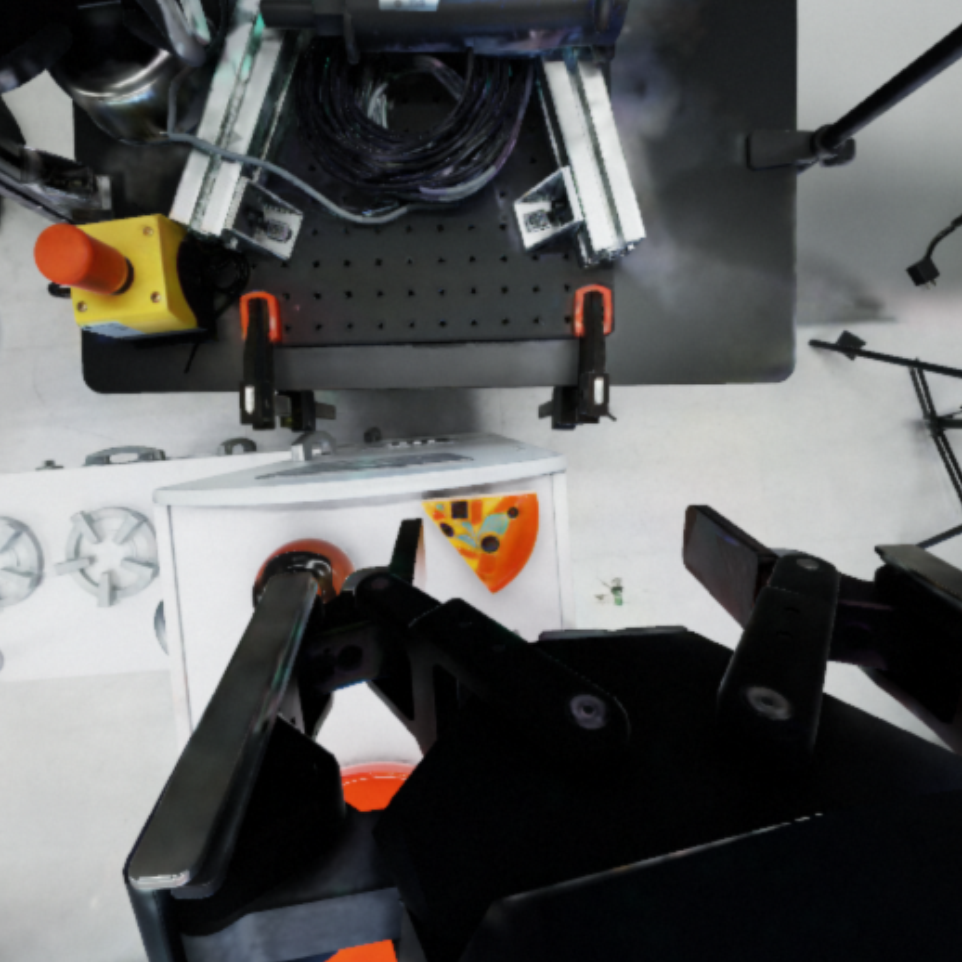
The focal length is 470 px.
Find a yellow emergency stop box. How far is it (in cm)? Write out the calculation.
Pixel: (156, 279)
Opposite edges: (118, 219), (130, 343)
Apparent size = √((130 − 118)² + (343 − 219)²) = 125 px
Actual size ≈ 9.7 cm
Depth = focal length × actual size / apparent size = 470 × 9.7 / 125 = 36.5 cm
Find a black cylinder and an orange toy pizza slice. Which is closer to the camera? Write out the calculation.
Black cylinder: pixel (546, 23), depth ≈ 30.8 cm
Orange toy pizza slice: pixel (493, 533), depth ≈ 27.5 cm
Depths: 27.5 < 30.8
Answer: orange toy pizza slice
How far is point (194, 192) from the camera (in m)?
0.339
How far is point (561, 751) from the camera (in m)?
0.064
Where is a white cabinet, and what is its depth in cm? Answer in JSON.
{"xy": [511, 463], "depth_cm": 25.9}
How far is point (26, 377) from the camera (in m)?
1.107
